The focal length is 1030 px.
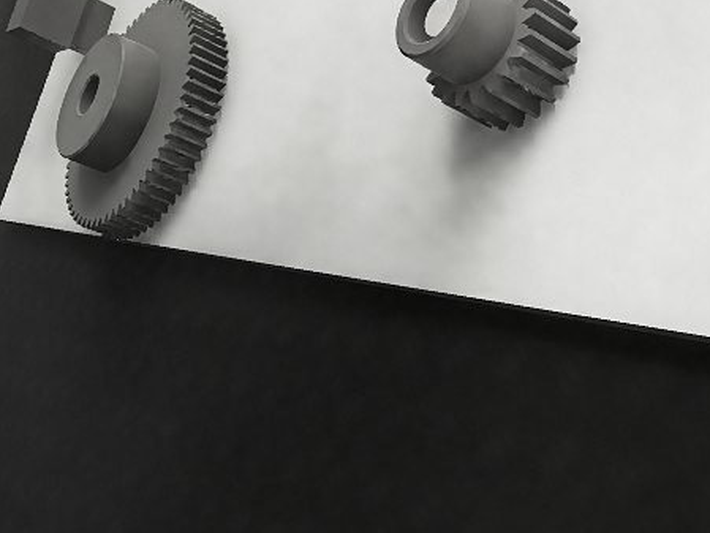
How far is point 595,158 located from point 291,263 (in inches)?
2.79

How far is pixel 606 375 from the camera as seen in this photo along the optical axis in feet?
0.458

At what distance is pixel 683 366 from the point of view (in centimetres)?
13.1

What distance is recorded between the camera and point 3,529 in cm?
27.5

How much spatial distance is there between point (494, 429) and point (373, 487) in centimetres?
2.7

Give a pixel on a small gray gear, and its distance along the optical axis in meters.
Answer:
(483, 54), 0.149 meters

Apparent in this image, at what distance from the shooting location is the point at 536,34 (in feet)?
0.485

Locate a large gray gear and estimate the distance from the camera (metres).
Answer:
(128,114), 0.241 metres

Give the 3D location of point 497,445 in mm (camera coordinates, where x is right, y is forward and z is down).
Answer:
(21, 151, 26)

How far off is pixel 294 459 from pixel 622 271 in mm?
77

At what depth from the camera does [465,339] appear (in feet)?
0.533

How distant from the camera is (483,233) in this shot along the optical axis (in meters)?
0.158

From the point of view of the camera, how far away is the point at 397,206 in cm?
17.7

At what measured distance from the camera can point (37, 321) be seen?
302mm

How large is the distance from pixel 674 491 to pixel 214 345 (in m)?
0.117

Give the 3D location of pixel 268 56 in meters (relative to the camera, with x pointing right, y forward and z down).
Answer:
(-0.020, 0.230, -0.048)
